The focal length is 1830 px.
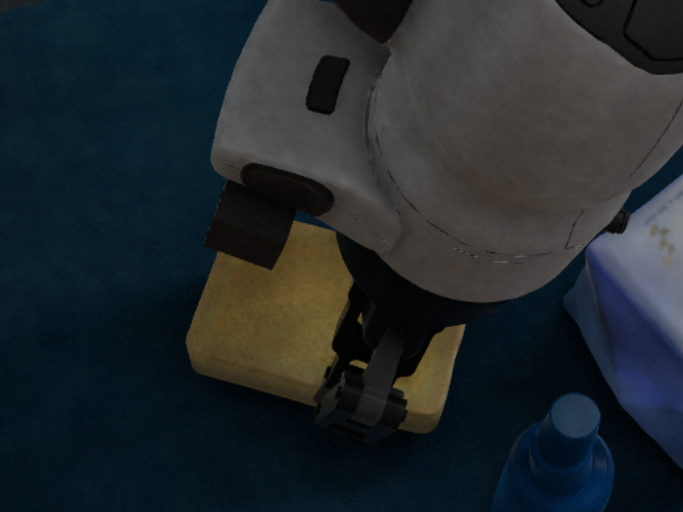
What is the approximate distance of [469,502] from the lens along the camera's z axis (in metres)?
0.775

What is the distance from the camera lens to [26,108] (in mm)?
863

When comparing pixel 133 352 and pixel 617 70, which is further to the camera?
pixel 133 352

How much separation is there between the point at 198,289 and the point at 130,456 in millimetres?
83

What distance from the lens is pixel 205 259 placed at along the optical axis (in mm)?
827

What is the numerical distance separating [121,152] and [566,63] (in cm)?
41.7

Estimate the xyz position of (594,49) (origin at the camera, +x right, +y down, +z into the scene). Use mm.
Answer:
(64, -52, 461)

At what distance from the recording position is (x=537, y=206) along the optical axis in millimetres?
535

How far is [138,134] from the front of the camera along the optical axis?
0.856 metres

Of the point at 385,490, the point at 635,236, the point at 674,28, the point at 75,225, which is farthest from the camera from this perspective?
the point at 75,225

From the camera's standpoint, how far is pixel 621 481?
778mm

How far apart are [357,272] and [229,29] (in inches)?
10.49

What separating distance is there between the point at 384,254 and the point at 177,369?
0.736ft

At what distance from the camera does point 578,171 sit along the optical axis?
50.6cm

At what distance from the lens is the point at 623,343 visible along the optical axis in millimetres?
730

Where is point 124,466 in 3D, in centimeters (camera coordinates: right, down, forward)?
(-9.3, 9.0, 78.6)

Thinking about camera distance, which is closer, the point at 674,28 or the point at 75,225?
the point at 674,28

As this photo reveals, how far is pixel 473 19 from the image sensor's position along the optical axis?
48.5cm

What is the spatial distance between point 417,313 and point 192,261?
207mm

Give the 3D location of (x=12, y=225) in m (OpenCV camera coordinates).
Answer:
(-0.150, -0.014, 0.837)

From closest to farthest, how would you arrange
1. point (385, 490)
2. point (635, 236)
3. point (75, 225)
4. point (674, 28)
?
point (674, 28) → point (635, 236) → point (385, 490) → point (75, 225)

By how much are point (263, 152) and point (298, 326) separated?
0.188 metres

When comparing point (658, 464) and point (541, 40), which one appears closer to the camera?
point (541, 40)
